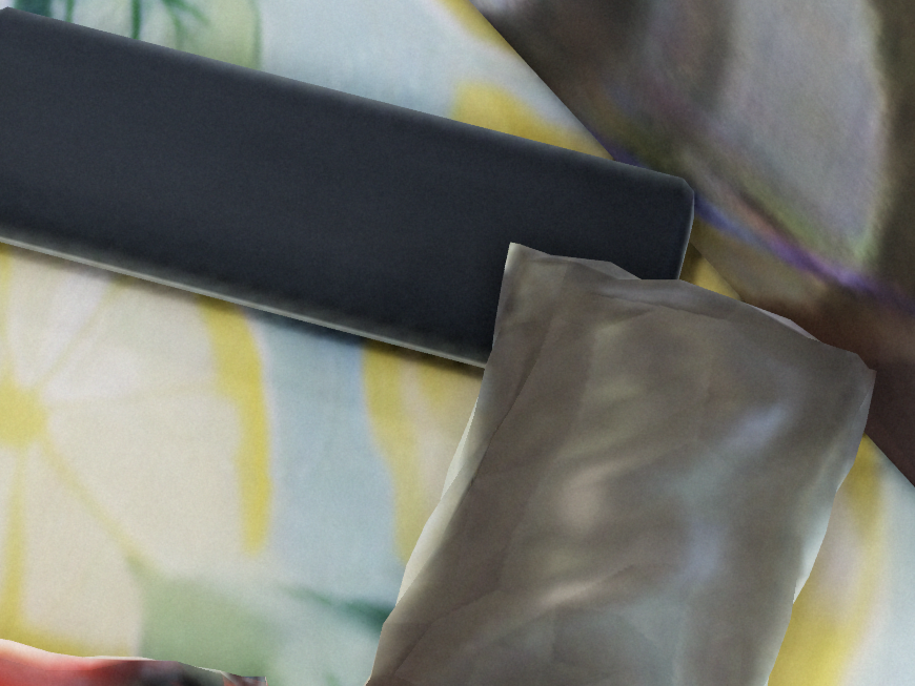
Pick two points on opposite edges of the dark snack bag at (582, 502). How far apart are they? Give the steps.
True size ≈ 4.4 cm
Edges: (452, 459), (808, 577)
Size in the image = √((808 - 452)² + (577 - 459)²) = 375 px
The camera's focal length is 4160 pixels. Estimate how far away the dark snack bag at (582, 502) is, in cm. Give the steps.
Depth = focal length × true size / size in the image = 4160 × 4.4 / 375 = 48.8 cm
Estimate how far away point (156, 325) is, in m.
0.547
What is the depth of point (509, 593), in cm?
47.5
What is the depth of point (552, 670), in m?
0.474
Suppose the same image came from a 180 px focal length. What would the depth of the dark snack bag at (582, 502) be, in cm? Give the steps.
Depth = focal length × true size / size in the image = 180 × 4.4 / 375 = 2.1 cm
